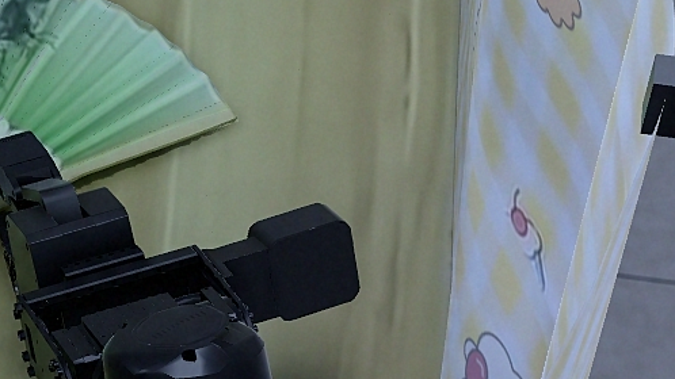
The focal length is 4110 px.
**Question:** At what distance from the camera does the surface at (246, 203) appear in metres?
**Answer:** I'd estimate 2.26 m.

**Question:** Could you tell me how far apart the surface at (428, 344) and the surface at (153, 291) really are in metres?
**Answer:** Around 0.21 m.

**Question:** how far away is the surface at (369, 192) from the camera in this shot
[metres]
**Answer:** It's roughly 2.27 m from the lens.

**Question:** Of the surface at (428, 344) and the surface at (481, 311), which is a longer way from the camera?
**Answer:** Farther: the surface at (428, 344)

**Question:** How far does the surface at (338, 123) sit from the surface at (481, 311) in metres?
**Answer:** My estimate is 0.46 m.

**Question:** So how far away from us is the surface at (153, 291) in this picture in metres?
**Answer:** It's 2.07 m away.

